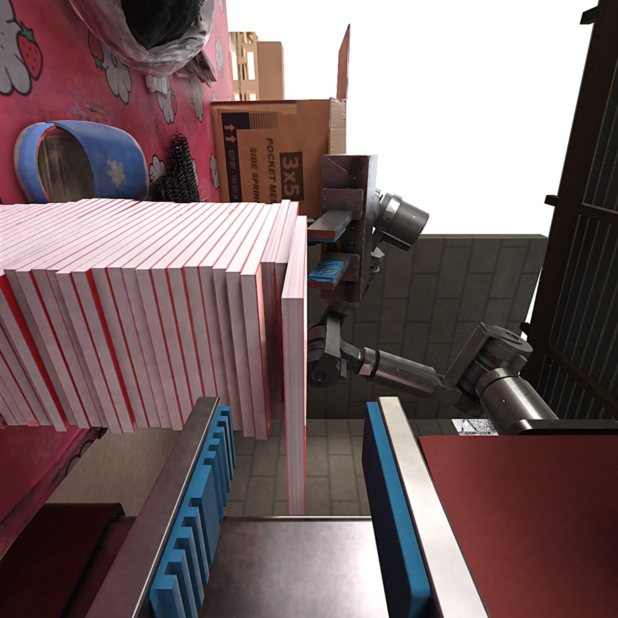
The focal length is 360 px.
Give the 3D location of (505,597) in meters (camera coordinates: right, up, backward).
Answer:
(0.146, -0.214, -0.266)

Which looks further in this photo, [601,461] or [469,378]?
[469,378]

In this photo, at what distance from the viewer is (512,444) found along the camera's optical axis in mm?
391

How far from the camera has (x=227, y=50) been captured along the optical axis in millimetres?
936

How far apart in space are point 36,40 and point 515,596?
1.837 feet

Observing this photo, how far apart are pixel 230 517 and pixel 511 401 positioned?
1.377 feet

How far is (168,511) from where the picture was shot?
0.213 ft

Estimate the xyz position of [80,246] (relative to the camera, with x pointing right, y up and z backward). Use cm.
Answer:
(-10.1, 2.7, -15.8)

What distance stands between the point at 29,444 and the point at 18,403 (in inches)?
5.55

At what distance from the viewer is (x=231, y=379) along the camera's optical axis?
0.506ft

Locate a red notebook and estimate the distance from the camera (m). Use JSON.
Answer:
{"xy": [296, 449], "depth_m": 0.111}

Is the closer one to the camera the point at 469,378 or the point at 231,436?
the point at 231,436

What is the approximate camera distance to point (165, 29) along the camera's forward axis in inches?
15.08

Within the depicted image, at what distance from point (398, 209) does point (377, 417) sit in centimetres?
47.3

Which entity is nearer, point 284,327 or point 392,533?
point 392,533

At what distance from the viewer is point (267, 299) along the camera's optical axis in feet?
0.473

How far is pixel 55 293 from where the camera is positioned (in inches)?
5.44

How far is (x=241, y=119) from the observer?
0.784 m
